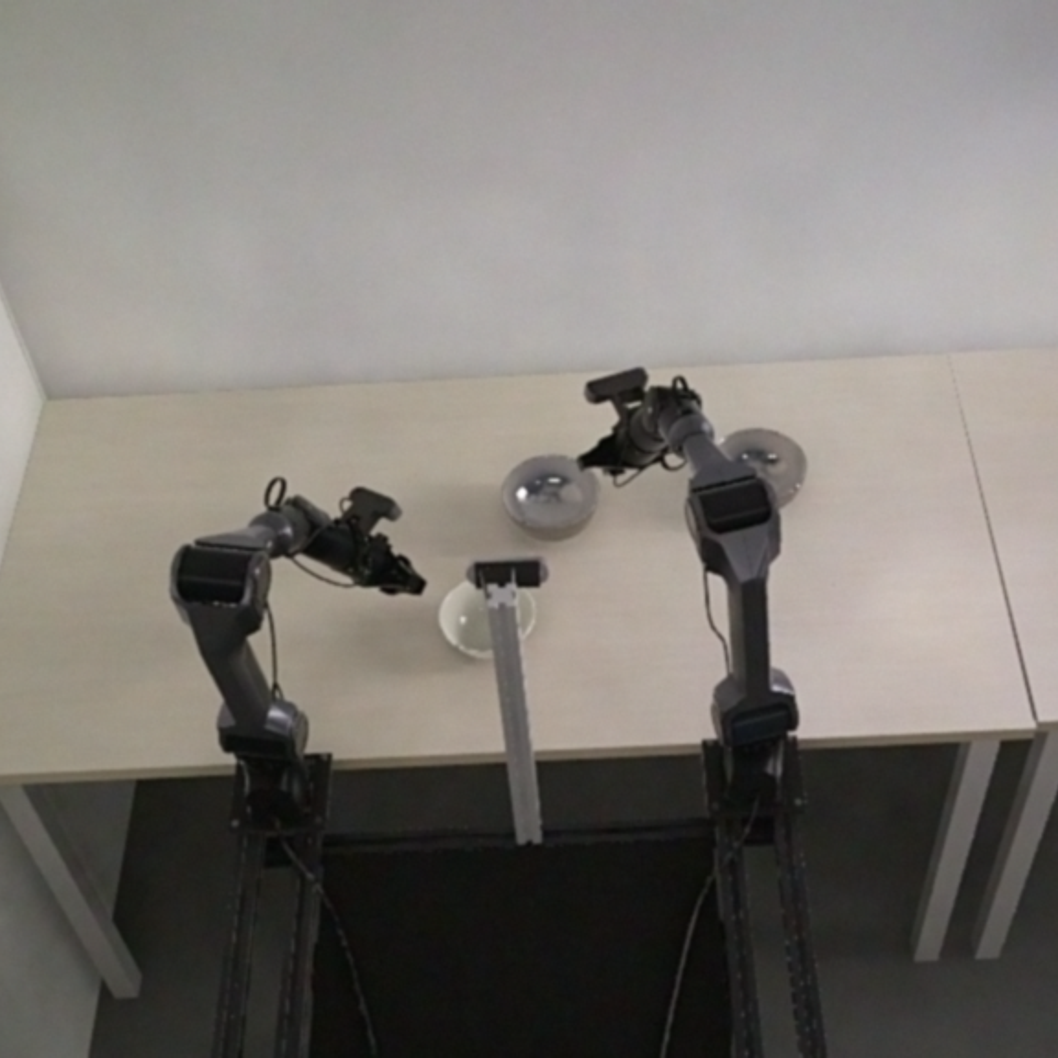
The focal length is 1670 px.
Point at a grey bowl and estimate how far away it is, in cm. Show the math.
Location: (544, 489)
Edges: (501, 499), (598, 499)
Size in pixels = 598 - 501 = 97 px
Actual size ≈ 13.9 cm
Distance from the camera = focal length · actual size / size in pixels = 1670 · 13.9 / 97 = 239.3 cm
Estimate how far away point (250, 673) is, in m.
1.89
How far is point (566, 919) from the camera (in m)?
2.03
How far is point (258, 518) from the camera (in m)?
1.97
